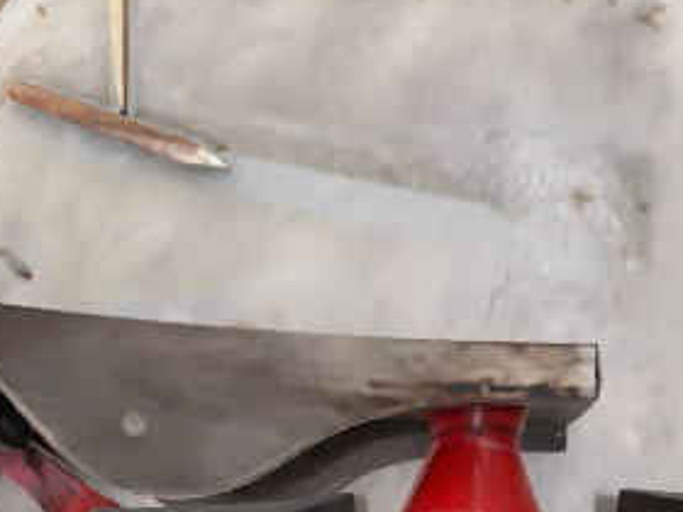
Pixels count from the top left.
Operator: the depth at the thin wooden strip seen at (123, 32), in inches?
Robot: Roughly 9.9 in.
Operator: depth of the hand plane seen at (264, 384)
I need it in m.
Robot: About 0.138 m.
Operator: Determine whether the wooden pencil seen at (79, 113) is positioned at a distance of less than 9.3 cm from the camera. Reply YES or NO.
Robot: NO
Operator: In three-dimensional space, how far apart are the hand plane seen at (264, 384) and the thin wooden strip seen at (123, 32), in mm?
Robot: Approximately 167 mm.
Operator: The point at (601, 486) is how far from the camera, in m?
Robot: 0.165 m or so.
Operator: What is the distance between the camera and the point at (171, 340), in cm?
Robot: That's 14.4 cm.
